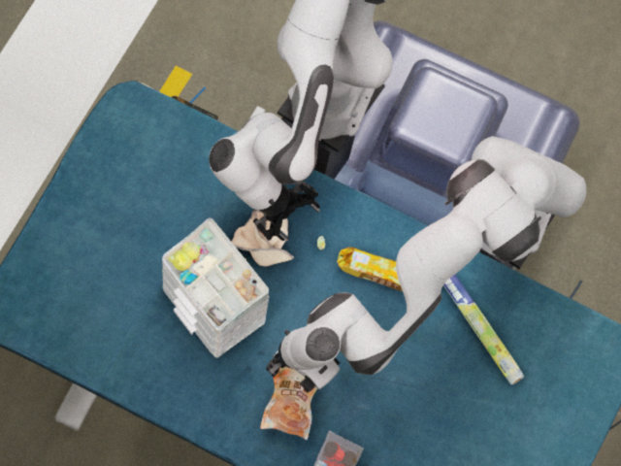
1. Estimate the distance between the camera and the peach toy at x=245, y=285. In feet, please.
Roughly 13.8 feet
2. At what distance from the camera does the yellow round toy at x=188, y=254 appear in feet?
Roughly 13.9 feet
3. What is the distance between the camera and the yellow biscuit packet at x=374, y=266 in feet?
Roughly 14.7 feet
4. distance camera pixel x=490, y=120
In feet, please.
Roughly 15.2 feet
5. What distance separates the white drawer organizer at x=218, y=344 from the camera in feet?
Roughly 14.1 feet
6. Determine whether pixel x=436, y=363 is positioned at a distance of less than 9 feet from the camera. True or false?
False
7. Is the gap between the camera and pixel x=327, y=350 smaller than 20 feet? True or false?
True
